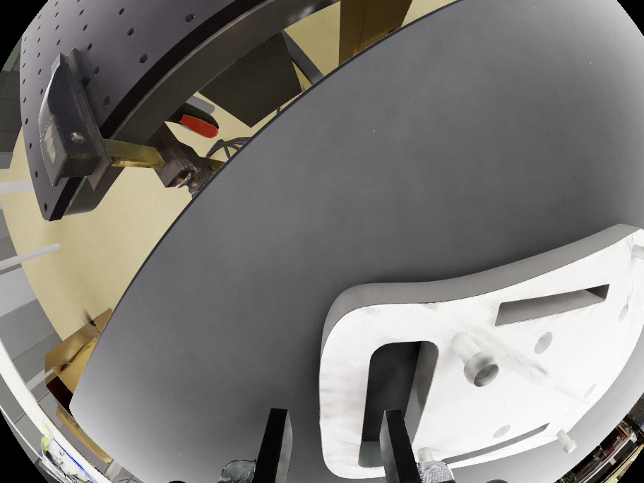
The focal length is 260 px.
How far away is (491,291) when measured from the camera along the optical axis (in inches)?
3.25

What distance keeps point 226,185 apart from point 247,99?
24.57 inches

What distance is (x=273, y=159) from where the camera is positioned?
98mm

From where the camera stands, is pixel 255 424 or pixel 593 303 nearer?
pixel 593 303

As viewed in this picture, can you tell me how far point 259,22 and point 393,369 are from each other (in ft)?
0.64

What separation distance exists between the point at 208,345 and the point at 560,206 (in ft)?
0.66

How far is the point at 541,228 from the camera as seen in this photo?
3.81 inches

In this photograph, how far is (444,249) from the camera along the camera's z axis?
0.10 m

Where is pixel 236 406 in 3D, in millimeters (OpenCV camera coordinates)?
(-52, 98, 126)

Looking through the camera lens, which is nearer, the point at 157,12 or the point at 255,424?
the point at 157,12

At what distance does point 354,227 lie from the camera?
10.2 cm

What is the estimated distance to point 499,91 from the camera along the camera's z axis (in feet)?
0.28

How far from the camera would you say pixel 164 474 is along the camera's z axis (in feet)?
0.55

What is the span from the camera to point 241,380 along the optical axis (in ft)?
0.40

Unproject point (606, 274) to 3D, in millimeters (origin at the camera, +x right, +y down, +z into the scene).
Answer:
(156, 18, 77)

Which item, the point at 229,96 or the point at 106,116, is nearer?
the point at 106,116

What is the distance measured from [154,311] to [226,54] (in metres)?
0.15

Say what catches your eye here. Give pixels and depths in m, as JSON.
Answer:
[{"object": "white board", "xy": [538, 347], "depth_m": 0.089}]
